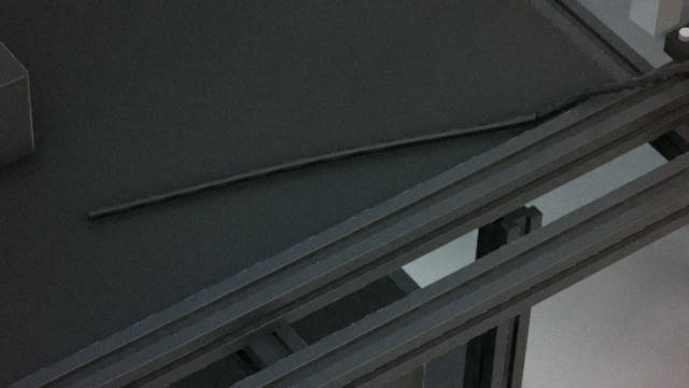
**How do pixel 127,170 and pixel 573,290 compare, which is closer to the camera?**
That would be pixel 127,170.

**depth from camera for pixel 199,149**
1.63 m from the camera.

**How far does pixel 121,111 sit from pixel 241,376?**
It's about 0.22 m.

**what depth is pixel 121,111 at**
Somewhere near 1.65 m.

